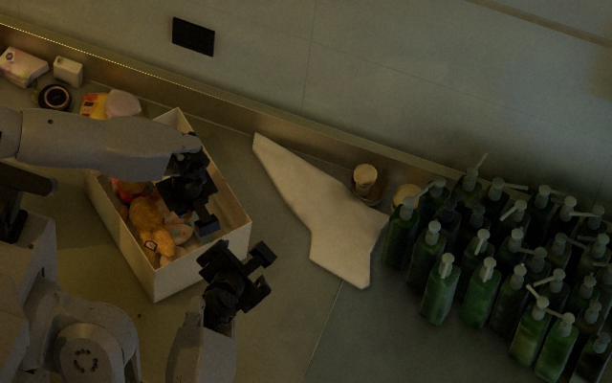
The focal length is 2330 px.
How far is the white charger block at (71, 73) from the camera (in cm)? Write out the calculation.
True span: about 6.1 cm
Edges: (53, 66), (82, 77)
Span in pixels = sqrt((82 - 53)^2 + (77 - 66)^2) = 31 px
Depth = focal length * true span / span in pixels = 2330 * 6.1 / 31 = 458.5 cm
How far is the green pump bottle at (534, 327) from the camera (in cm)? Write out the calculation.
True span: about 5.3 cm
Edges: (519, 323), (545, 330)
Span in pixels = sqrt((545 - 519)^2 + (330 - 323)^2) = 27 px
Depth = focal length * true span / span in pixels = 2330 * 5.3 / 27 = 457.4 cm
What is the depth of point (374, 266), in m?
4.586
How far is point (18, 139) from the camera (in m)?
4.186
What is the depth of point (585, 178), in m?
4.467
